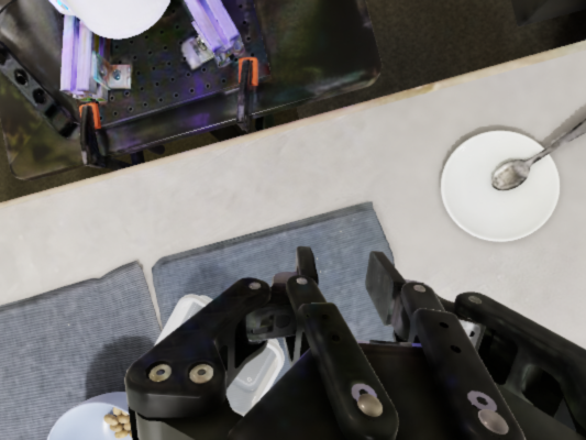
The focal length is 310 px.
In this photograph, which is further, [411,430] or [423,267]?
[423,267]

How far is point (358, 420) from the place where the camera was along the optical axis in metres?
0.062

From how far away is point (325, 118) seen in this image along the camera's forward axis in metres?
0.432

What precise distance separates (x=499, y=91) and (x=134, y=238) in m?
0.540

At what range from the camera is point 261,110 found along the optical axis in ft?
1.508

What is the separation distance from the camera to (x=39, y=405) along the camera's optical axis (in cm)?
44.9

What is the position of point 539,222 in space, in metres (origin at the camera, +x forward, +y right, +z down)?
(0.399, 0.303, 0.004)

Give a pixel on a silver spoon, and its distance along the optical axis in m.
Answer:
[515, 178], 0.407 m

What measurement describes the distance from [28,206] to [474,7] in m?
1.478

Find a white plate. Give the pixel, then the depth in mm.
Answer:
(473,212), 411 mm

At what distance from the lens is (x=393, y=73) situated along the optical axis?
1173 mm

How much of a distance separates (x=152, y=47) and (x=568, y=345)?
55.5cm

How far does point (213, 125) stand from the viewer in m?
0.465

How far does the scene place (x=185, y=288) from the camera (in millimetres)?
438

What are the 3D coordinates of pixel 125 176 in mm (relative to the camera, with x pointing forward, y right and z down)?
(450, -250, -65)

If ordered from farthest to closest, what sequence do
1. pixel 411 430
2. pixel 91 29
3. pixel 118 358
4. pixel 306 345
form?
pixel 118 358
pixel 91 29
pixel 306 345
pixel 411 430

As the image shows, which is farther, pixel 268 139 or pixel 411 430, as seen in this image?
pixel 268 139

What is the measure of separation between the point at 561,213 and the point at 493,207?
0.276 ft

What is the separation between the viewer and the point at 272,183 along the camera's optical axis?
435 millimetres
